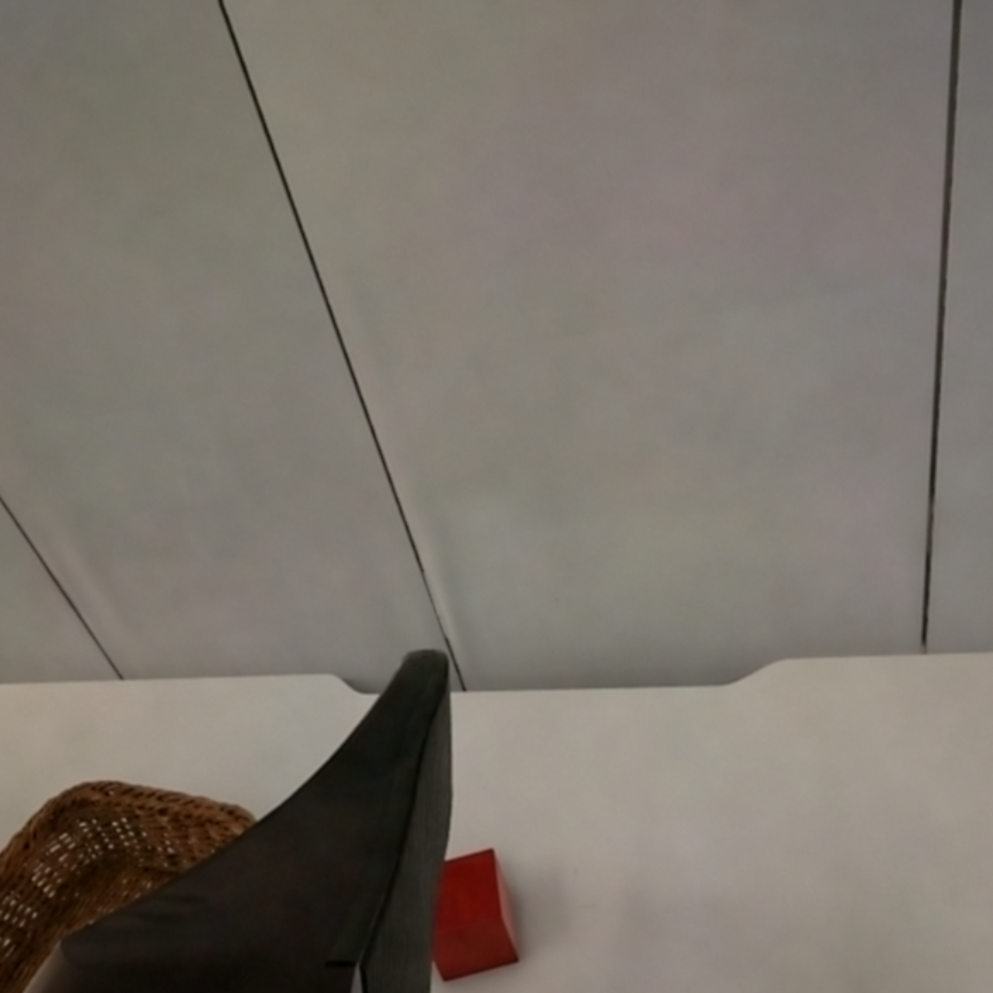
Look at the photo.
In the gripper's forward direction, the gap from the tips to the spot at (554, 235) measures 430 mm.
Depth-wise, along the approach, the spot at (581, 23) lies in front of the fingers by 405 mm.
